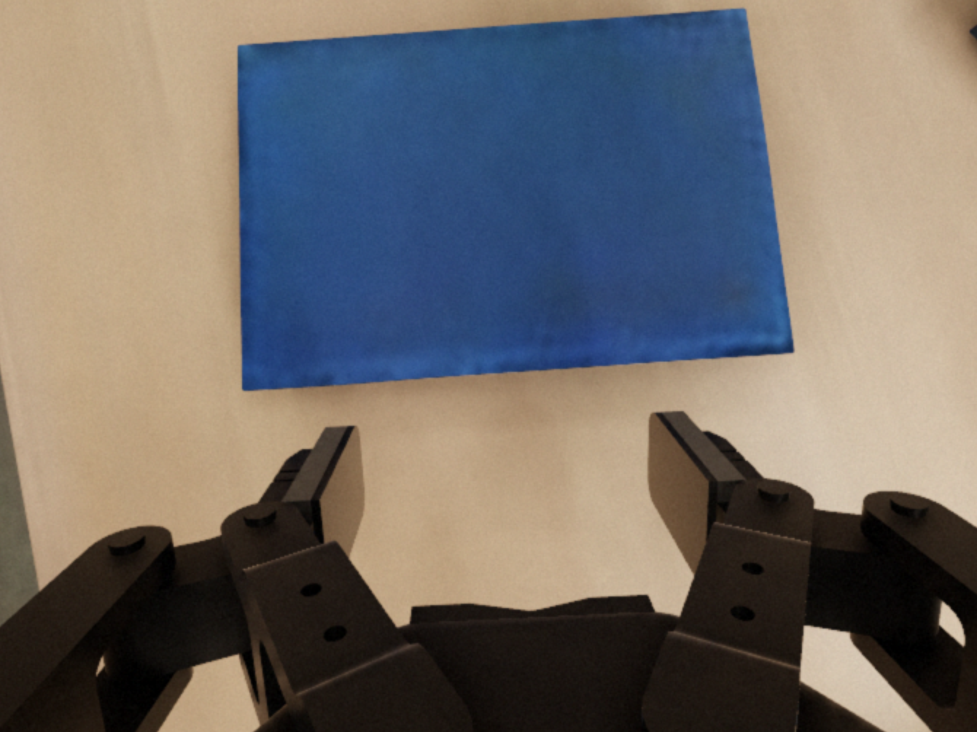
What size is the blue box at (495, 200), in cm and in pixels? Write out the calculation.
True size: about 15.6 cm
Endpoints: (239, 219), (771, 180)
Apparent size = sqrt((771 - 239)^2 + (219 - 180)^2) = 533 px
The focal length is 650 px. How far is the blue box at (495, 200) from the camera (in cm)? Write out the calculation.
Distance from the camera = focal length * true size / apparent size = 650 * 15.6 / 533 = 19.0 cm
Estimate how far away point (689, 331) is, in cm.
18.2
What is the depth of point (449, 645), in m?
0.076
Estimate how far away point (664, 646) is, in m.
0.063
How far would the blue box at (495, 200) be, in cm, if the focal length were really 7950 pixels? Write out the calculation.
Distance from the camera = focal length * true size / apparent size = 7950 * 15.6 / 533 = 232.7 cm
